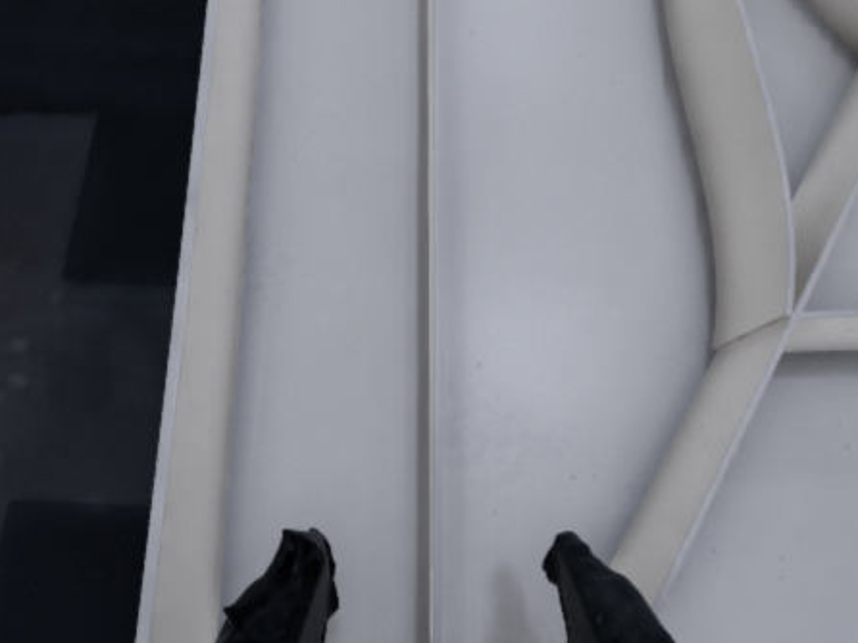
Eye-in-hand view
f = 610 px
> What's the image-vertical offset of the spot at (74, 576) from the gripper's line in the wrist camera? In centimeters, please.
Down: 4.8 cm.
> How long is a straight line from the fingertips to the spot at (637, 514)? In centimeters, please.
6.8 cm.
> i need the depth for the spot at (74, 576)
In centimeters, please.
15.5 cm.
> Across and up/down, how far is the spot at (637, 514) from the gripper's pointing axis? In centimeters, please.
Right: 4.8 cm, then down: 3.3 cm.
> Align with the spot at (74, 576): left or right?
Left.
